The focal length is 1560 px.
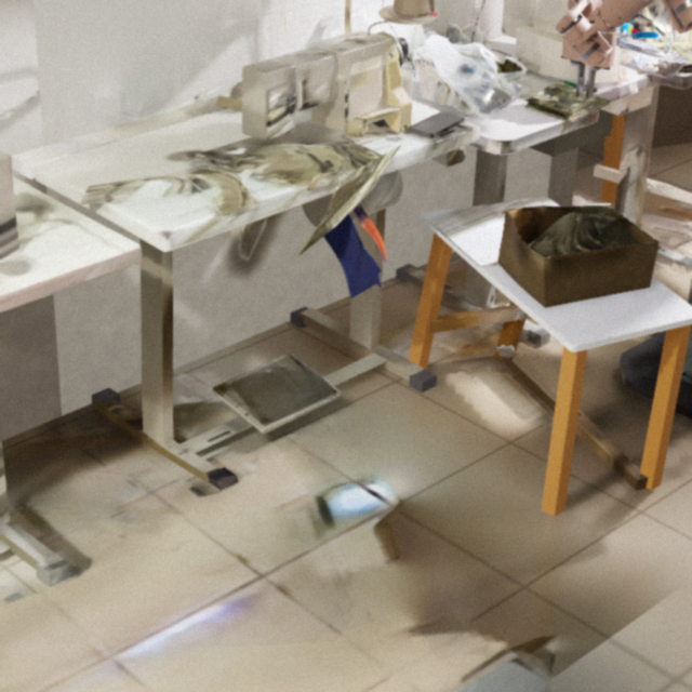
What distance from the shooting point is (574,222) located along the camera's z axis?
12.710ft

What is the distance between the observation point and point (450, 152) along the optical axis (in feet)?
13.001

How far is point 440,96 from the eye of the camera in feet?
13.736

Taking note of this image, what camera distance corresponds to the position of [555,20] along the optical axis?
437.4 cm

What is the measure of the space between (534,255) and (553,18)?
3.318 ft

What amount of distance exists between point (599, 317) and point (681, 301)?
233 mm

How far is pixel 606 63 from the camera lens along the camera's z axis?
4084 millimetres

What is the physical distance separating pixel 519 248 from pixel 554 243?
0.154m

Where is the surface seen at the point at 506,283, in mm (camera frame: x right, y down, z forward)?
(392, -152, 3814)

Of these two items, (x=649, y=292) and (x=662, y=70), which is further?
(x=662, y=70)

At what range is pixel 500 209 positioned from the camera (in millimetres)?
4205

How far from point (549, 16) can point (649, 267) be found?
3.154 feet

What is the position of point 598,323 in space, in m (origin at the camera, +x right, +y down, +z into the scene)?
(0.590, -0.052, 3.646)

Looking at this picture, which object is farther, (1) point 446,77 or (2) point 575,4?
(1) point 446,77

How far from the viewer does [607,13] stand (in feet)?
12.124

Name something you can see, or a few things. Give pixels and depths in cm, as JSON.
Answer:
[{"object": "black smartphone", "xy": [434, 129], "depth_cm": 388.8}, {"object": "small white table", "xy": [615, 321], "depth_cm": 365.8}, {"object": "camouflage fabric", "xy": [264, 161], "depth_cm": 365.9}]

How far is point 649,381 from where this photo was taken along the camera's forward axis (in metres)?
4.275
